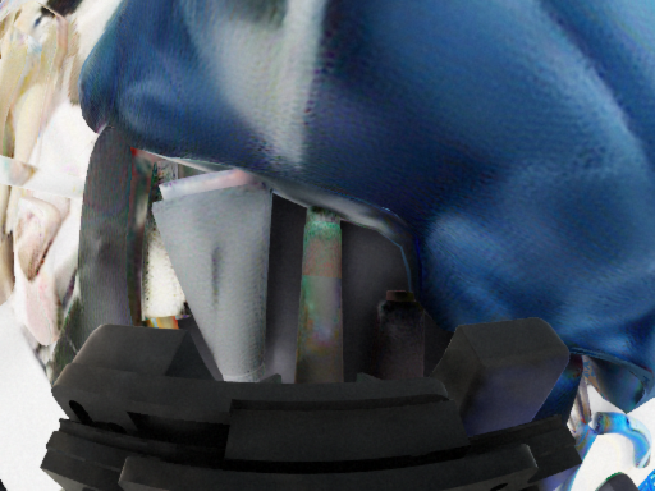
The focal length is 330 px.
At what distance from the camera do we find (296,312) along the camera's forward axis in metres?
0.185

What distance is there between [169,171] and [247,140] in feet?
0.299

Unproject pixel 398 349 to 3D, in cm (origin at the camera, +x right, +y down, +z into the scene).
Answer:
(3.4, 5.0, 15.2)

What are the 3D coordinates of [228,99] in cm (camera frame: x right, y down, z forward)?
(-3.6, -5.3, 10.9)

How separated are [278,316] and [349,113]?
124mm

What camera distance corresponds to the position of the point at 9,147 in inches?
8.12

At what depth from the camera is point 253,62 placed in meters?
0.091

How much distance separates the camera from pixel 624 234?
7.5 cm

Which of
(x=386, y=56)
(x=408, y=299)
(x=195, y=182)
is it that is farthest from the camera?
(x=408, y=299)

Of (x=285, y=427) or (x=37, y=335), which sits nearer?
(x=285, y=427)

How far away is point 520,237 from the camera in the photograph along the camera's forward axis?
4.03 inches

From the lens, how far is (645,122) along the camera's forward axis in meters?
0.059

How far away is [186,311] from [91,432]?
0.149 meters

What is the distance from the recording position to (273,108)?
105 mm

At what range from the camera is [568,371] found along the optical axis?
98 millimetres

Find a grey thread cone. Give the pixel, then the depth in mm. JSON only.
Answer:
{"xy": [225, 219], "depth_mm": 139}

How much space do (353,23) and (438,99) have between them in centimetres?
3.1
